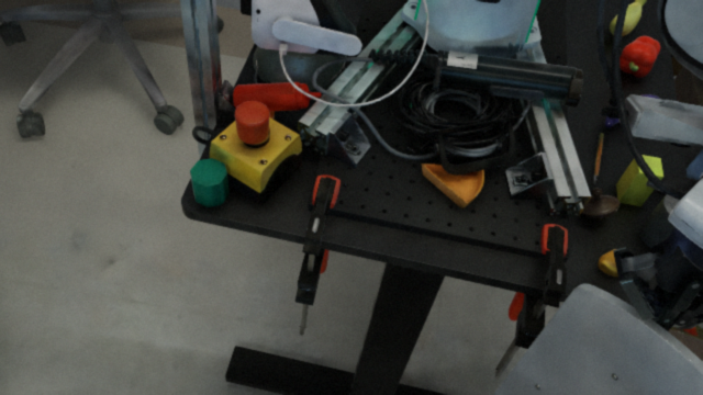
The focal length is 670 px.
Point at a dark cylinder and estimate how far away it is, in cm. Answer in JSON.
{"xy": [471, 69], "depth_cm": 82.7}
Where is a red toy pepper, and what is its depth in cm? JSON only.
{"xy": [634, 53], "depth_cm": 94.1}
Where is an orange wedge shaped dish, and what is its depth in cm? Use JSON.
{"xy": [462, 183], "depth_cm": 80.0}
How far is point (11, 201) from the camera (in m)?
1.578
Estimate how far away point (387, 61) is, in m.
0.863
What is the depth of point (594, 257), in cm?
77.7
